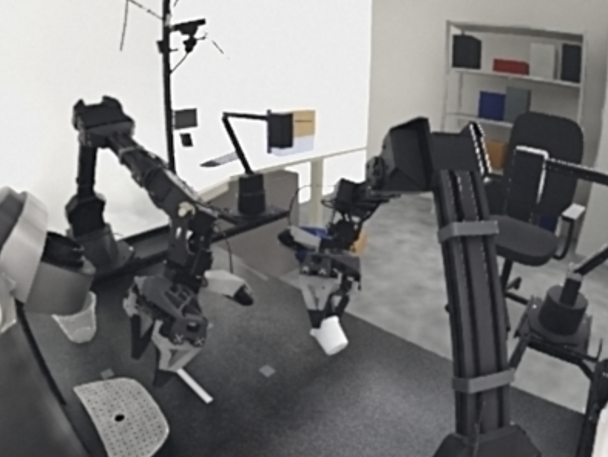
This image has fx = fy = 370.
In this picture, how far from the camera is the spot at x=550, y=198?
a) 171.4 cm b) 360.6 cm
a)
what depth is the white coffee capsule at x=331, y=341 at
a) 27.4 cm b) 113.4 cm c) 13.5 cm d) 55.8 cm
d)
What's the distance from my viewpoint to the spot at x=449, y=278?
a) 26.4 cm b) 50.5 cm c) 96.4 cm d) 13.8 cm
a)
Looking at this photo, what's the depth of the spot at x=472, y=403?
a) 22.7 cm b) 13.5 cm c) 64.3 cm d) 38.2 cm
a)
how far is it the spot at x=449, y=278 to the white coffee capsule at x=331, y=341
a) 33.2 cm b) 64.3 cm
a)
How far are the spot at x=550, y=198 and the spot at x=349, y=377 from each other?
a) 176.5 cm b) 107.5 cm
a)
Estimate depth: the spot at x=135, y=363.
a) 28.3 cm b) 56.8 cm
b)
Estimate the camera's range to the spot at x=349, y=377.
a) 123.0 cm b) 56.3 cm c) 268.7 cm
b)
